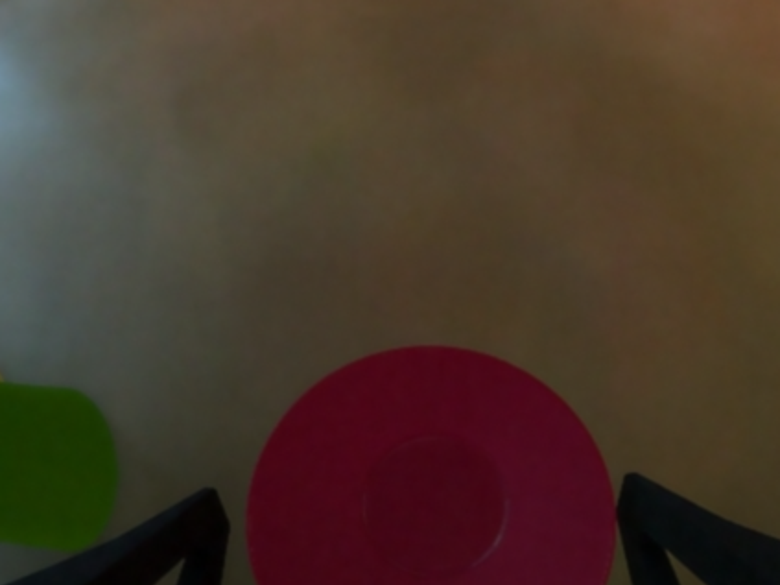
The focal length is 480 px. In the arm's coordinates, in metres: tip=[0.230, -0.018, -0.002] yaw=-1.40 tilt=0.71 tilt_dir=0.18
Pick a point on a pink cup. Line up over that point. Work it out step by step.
Pink cup: at (500, 556)
Where the gripper would land: (427, 496)
Gap right in the image ≈ 0.025 m
Gap up in the image ≈ -0.022 m
Image right, in the arm's axes = (cos(yaw), sin(yaw)) = (cos(-1.40), sin(-1.40)) = (0.170, -0.985)
Image up, in the arm's axes = (-sin(yaw), cos(yaw)) = (0.985, 0.170)
Move = gap right × image right + gap up × image up = 0.025 × (0.170, -0.985) + (-0.022) × (0.985, 0.170) = (-0.017, -0.028) m
Target = tip + move = (0.230, -0.018) + (-0.017, -0.028) = (0.213, -0.046) m
Length of the move = √((-0.017)² + (-0.028)²) = 0.033 m
Lined up to begin with (within 0.02 m)? 0.033 ≥ 0.02, so no
